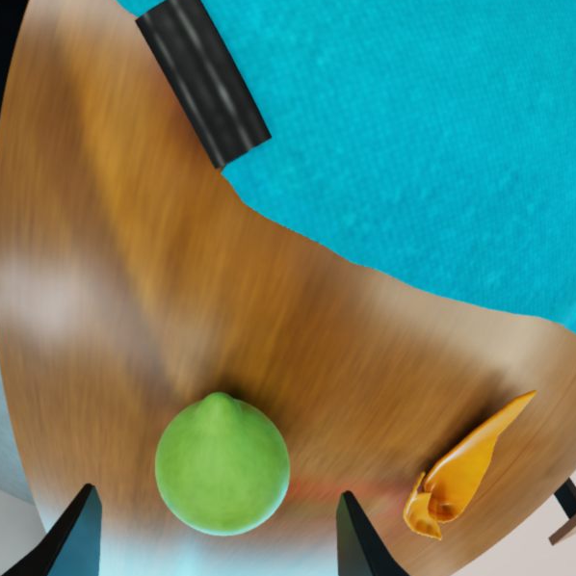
Prompt: How far in front of the tool tip does the surface at (172, 143) sit along the approach axis, ignoring sideways offset?
Response: 2.9 cm

Prompt: alignment move for the surface at (172, 143)?
Response: Left 1.2 cm; up 10.4 cm

